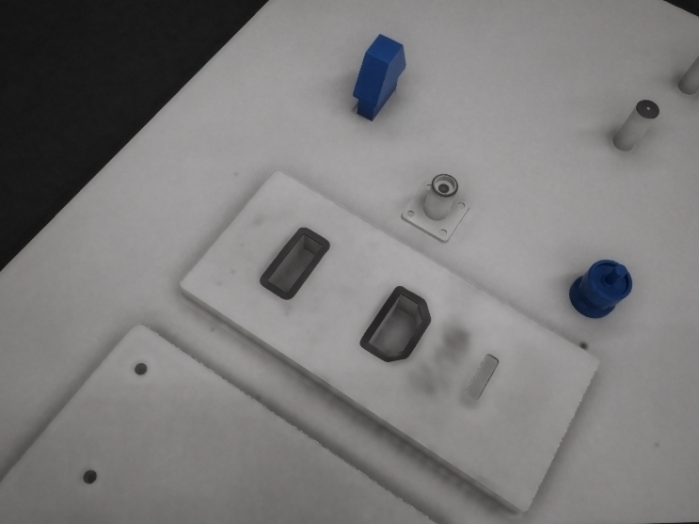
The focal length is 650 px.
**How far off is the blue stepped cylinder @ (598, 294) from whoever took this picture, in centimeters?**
19.3 cm

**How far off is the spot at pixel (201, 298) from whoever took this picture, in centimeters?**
19.1 cm

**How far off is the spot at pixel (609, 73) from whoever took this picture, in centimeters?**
24.9 cm

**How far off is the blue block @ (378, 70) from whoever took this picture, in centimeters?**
21.3 cm

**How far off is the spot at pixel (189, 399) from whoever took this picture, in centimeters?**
17.8 cm

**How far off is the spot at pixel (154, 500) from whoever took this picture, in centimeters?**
16.7 cm

